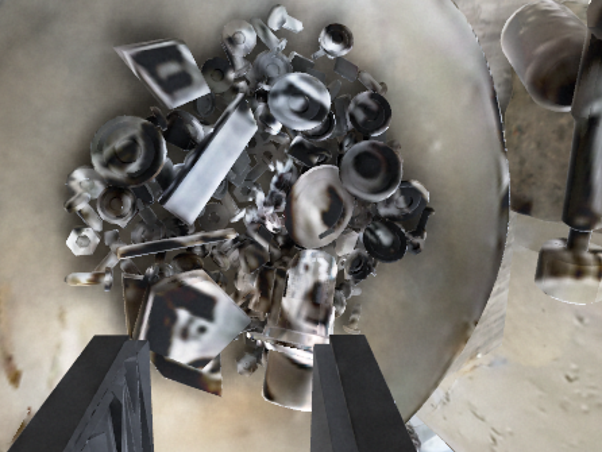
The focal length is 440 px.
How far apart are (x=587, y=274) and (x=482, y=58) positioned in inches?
3.13

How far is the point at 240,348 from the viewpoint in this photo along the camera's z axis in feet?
0.573

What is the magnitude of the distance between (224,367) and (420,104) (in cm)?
12.8

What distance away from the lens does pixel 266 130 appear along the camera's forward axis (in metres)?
0.142

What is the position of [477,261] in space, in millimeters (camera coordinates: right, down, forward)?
(80, 16, 210)

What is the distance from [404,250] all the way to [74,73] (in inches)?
5.21

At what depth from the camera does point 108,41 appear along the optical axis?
106 millimetres

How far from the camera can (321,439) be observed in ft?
0.228

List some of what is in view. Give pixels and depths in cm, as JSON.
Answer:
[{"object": "shiny flanged cylinder", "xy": [317, 271], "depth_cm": 15.1}, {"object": "angular metal fastener", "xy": [197, 328], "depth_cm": 13.8}, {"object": "round metal scrap", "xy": [309, 97], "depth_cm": 13.4}, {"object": "long grey bar", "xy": [240, 128], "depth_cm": 13.0}]

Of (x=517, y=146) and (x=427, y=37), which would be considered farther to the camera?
(x=517, y=146)

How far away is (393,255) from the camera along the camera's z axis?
0.179m

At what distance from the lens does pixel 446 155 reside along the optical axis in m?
0.190

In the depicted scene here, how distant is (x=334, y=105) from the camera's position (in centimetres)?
16.2

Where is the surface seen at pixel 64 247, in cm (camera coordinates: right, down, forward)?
(-6.6, 0.6, 12.0)

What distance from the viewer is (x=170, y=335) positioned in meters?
0.133

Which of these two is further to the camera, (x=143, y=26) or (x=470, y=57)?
(x=470, y=57)

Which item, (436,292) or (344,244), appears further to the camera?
(436,292)

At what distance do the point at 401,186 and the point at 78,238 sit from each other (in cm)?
11.8
